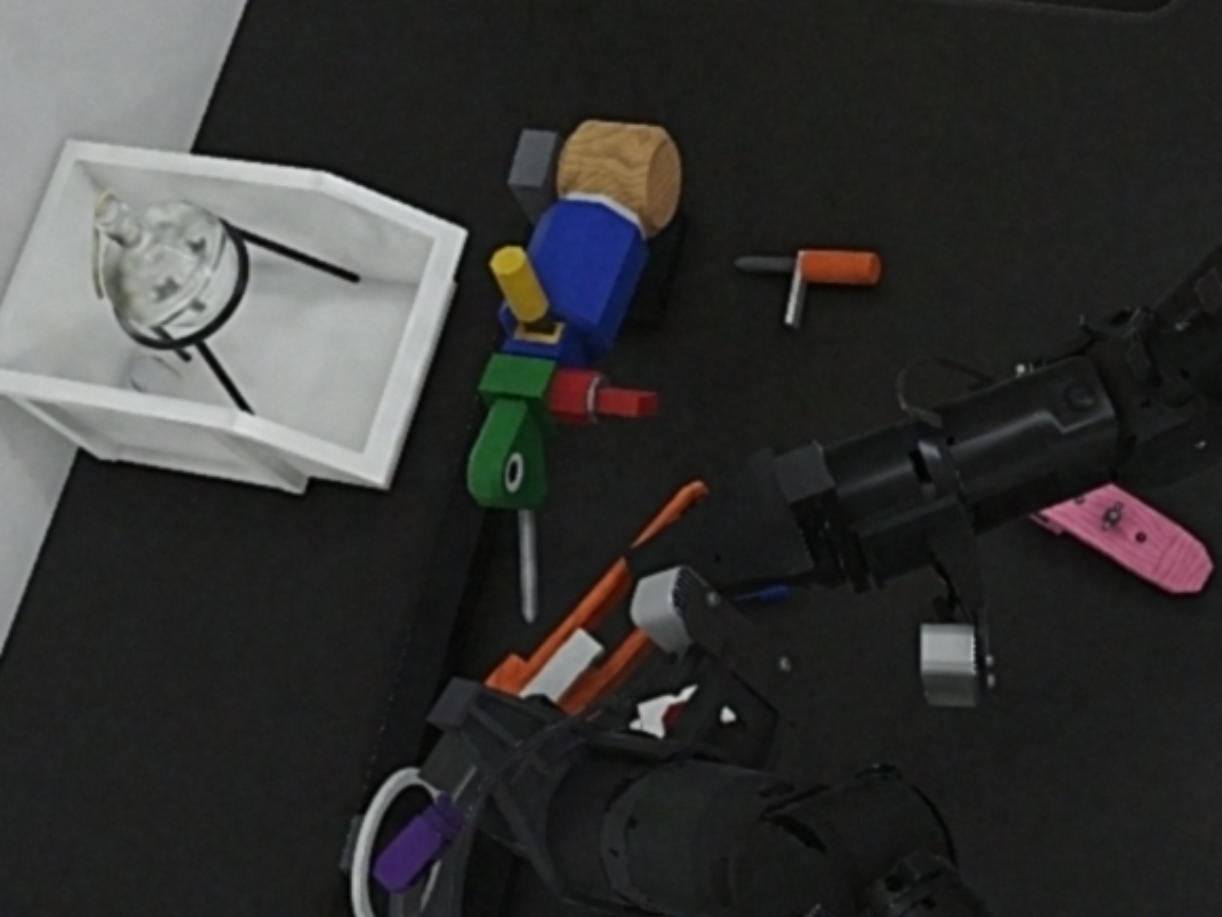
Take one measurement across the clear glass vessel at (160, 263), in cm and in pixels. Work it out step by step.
True size ≈ 6.7 cm
Opposite edges: (103, 263), (233, 263)
Apparent size = 233 - 103 = 130 px
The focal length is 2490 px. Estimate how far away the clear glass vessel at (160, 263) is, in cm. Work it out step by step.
Depth = focal length * true size / apparent size = 2490 * 6.7 / 130 = 128.3 cm
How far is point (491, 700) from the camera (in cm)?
93.0
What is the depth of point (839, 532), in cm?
99.8
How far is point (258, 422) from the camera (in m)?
1.32
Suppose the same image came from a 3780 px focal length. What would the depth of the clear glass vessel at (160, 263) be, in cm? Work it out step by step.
Depth = focal length * true size / apparent size = 3780 * 6.7 / 130 = 194.8 cm
